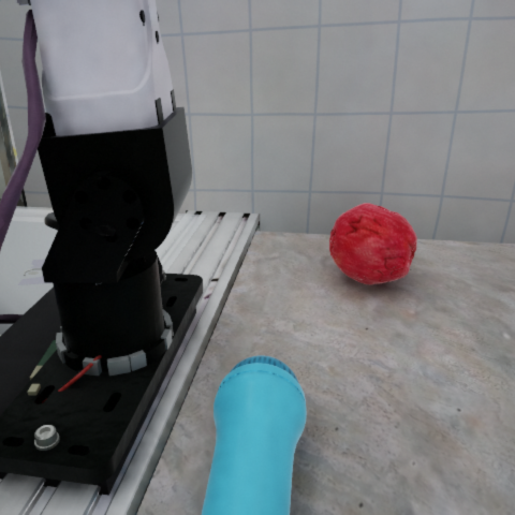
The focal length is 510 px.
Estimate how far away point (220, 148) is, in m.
0.585
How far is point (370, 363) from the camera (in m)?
0.331
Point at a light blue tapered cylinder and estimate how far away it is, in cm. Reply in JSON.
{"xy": [262, 394], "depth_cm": 23.9}
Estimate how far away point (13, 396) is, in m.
0.294
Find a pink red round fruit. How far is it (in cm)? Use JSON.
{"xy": [378, 250], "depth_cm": 39.2}
